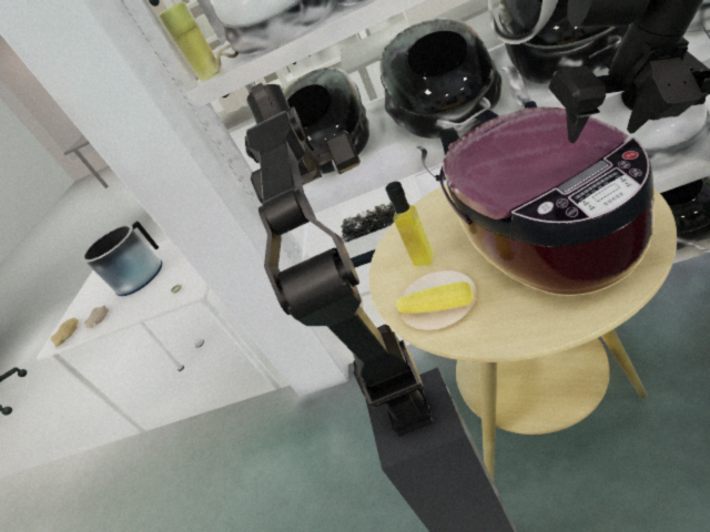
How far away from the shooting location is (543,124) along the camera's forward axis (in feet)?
2.614

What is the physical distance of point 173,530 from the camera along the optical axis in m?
1.654

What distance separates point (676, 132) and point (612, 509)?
1.101 m

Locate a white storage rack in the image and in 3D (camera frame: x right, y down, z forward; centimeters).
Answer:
(331, 33), at (-5.9, -57.4, 115.7)

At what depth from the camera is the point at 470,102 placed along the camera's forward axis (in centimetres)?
132.7

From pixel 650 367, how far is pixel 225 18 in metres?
1.548

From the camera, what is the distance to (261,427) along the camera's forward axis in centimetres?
184.3

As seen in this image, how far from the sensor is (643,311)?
1.550 m

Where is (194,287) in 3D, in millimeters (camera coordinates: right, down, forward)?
(-639, 86, 1866)

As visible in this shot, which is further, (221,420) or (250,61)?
(221,420)

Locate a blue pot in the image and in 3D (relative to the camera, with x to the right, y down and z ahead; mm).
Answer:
[117,261], at (-993, -21, 1954)

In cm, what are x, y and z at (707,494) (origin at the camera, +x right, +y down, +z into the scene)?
(84.8, 55.2, 112.8)

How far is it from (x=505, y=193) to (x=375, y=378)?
348 mm

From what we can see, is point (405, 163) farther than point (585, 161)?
Yes

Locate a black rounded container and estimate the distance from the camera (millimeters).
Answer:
[458,94], 1315 millimeters

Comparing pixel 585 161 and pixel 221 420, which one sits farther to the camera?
pixel 221 420

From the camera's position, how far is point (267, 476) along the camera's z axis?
1664 millimetres

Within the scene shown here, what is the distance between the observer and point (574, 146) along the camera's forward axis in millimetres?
734

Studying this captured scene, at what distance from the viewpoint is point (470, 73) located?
131.5 centimetres

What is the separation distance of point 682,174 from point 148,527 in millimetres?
2174
